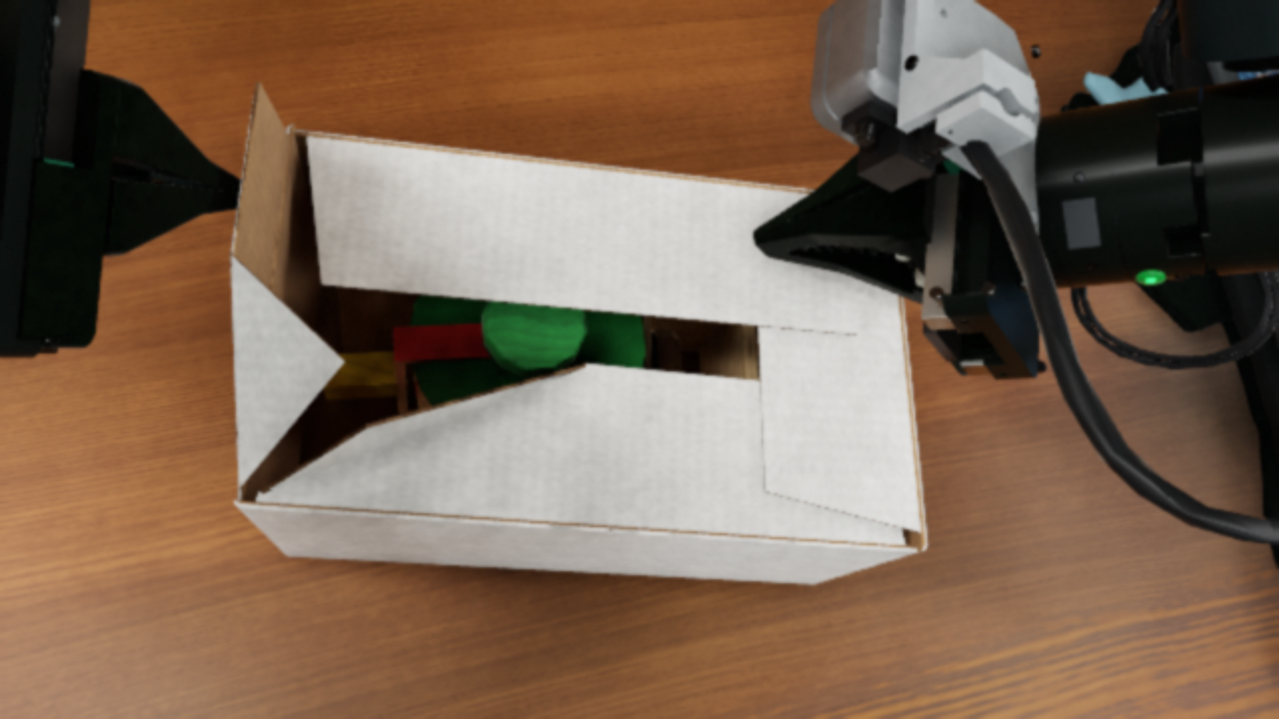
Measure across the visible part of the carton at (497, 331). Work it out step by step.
True size ≈ 24.7 cm
Edges: (231, 317), (908, 353)
Size in the image = √((908 - 231)² + (353 - 317)²) = 678 px
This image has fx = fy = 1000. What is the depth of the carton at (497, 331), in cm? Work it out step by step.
Depth = focal length × true size / size in the image = 1000 × 24.7 / 678 = 36.4 cm
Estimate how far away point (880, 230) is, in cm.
32.6
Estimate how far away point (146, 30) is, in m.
0.506
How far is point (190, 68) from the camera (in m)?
0.504
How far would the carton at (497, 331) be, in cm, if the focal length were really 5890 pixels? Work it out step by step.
Depth = focal length × true size / size in the image = 5890 × 24.7 / 678 = 214.6 cm
